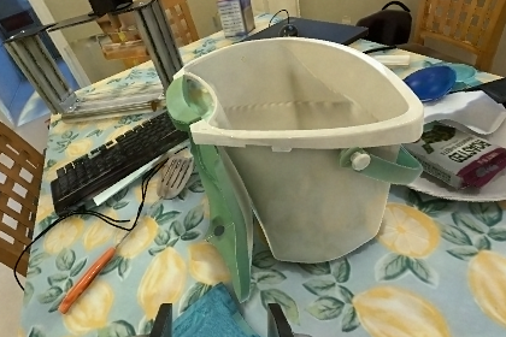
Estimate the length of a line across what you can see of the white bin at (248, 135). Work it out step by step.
Real size ≈ 31.1 cm
Edge pixels: (252, 40), (349, 252)
Size in the image = √((349 - 252)² + (252 - 40)²) = 233 px
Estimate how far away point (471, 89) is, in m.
0.495
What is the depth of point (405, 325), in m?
0.311
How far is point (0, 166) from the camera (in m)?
0.770
